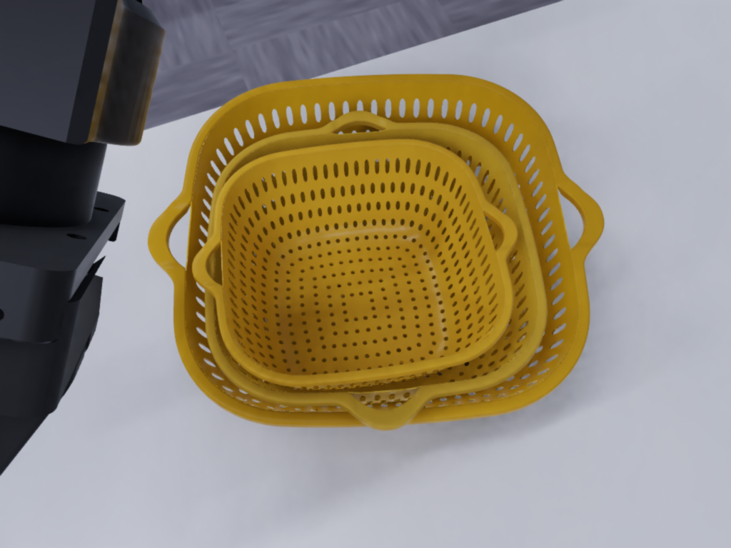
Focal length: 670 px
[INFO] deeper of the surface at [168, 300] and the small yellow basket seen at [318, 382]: the surface at [168, 300]
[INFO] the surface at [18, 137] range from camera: 12.9 centimeters
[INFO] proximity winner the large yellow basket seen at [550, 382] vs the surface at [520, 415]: the large yellow basket seen at [550, 382]
